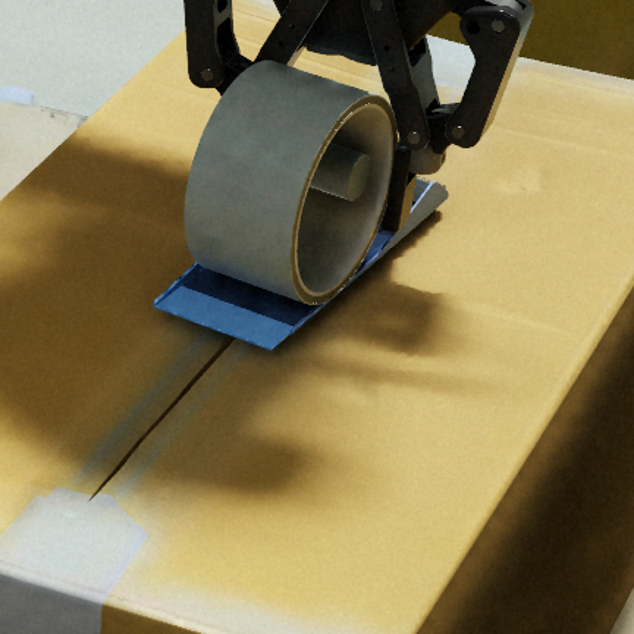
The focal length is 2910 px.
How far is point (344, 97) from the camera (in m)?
1.126
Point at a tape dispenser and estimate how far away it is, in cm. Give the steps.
Pixel: (278, 190)
Endpoints: (264, 347), (351, 86)
Size in the image = √((351 − 264)² + (347 − 86)²) = 275 px
Physical size ≈ 10.7 cm
Distance = focal length × physical size ÷ size in the image = 2910 × 10.7 ÷ 275 = 113.2 cm
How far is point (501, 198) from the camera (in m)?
1.261
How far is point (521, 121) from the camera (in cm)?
132.1
